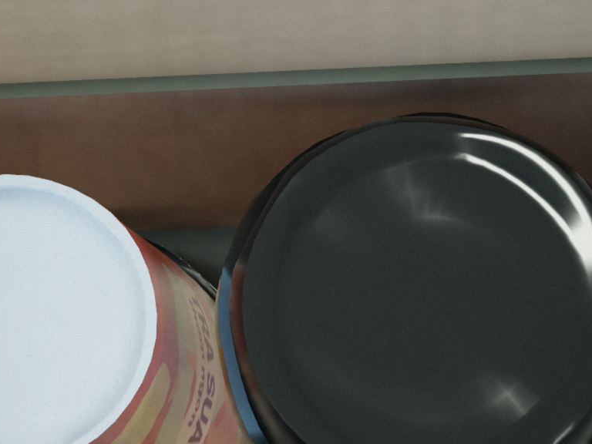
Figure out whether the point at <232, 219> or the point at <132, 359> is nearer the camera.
the point at <132, 359>

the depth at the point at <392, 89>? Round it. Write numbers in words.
sixty centimetres

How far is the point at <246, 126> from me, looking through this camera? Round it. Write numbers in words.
sixty-three centimetres

